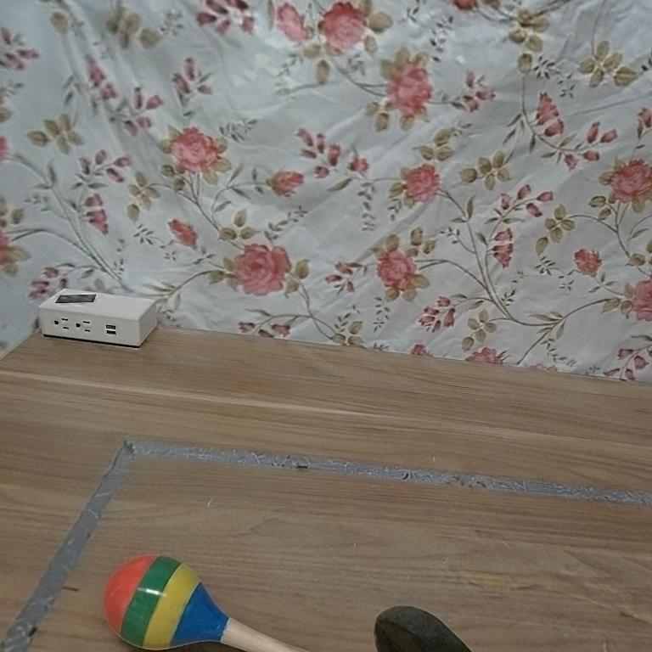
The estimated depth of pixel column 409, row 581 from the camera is 41.8 cm.
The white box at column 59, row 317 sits 67.4 cm from the camera.
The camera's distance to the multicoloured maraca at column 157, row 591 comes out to 32.7 cm.
